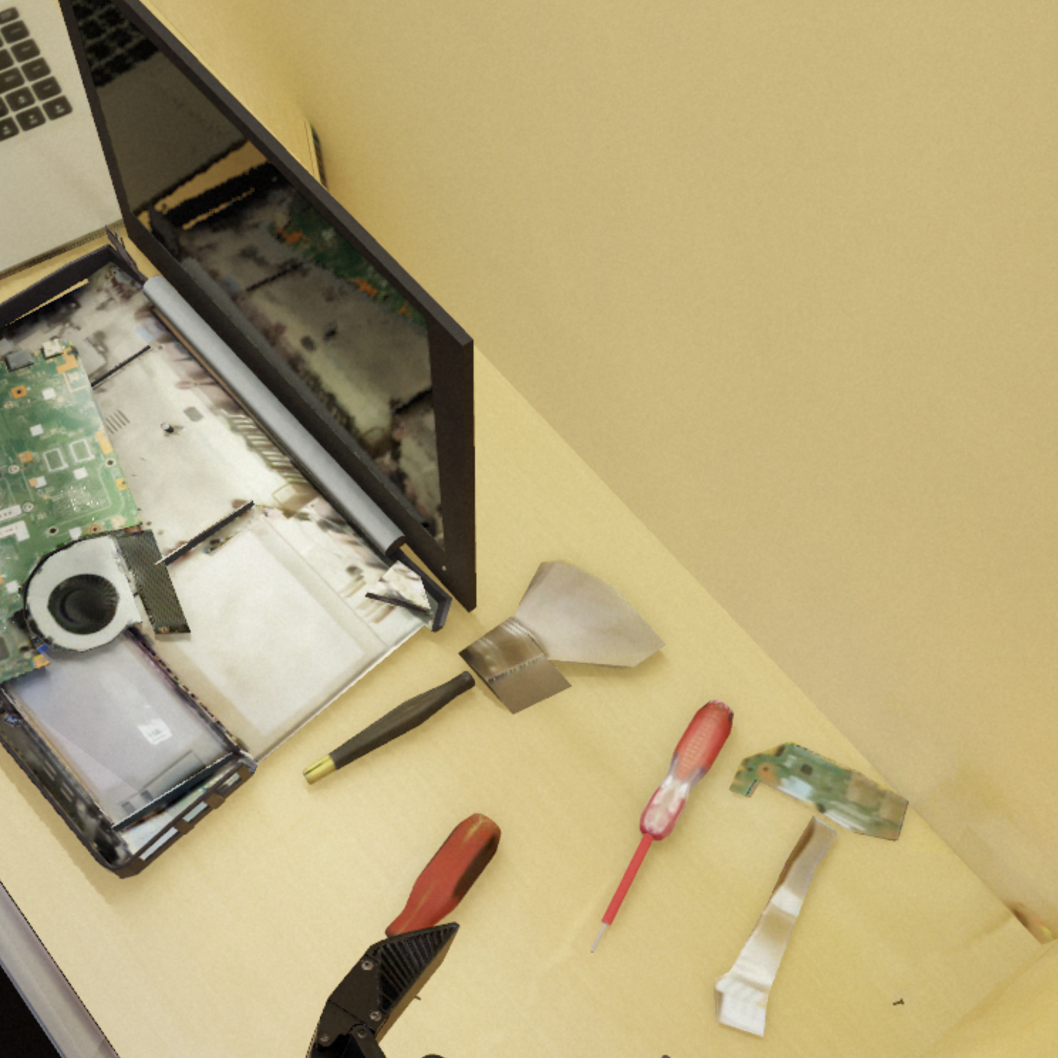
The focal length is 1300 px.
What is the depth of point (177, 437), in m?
0.809
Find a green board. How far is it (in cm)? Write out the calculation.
Location: (804, 770)
Edge pixels: (742, 760), (904, 814)
Span in the image = √((904 − 742)² + (814 − 760)²) = 171 px
Physical span ≈ 9.7 cm
Depth = focal length × physical span / span in the image = 1300 × 9.7 / 171 = 73.7 cm
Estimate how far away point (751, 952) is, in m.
0.712
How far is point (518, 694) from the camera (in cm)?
75.6
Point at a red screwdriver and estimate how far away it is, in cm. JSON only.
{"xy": [688, 754], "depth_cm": 73.3}
